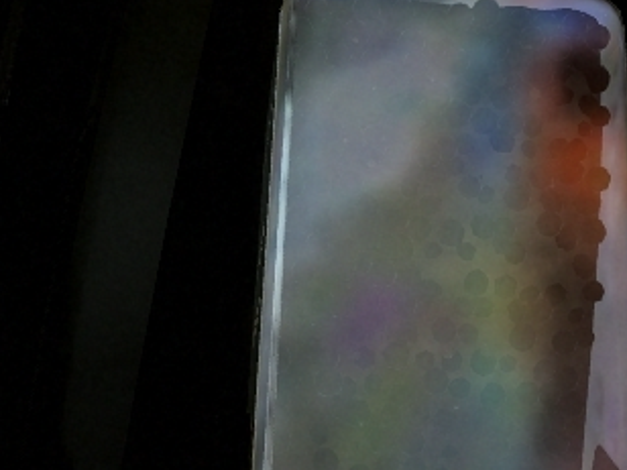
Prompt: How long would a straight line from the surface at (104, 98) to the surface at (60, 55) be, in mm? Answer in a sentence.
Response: From the surface at (104, 98) to the surface at (60, 55) it is 18 mm.

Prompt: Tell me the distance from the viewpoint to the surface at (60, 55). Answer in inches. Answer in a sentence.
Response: The z-distance from the camera to the surface at (60, 55) is 8.2 in.

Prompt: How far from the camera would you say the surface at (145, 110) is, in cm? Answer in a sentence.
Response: The z-distance from the camera to the surface at (145, 110) is 22.5 cm.

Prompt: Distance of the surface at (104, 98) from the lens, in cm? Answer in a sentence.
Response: Relative to the camera, the surface at (104, 98) sits at a depth of 22.4 cm.

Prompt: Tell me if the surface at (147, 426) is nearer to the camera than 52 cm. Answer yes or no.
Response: yes

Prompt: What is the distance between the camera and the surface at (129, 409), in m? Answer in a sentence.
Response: The surface at (129, 409) is at a depth of 0.218 m.

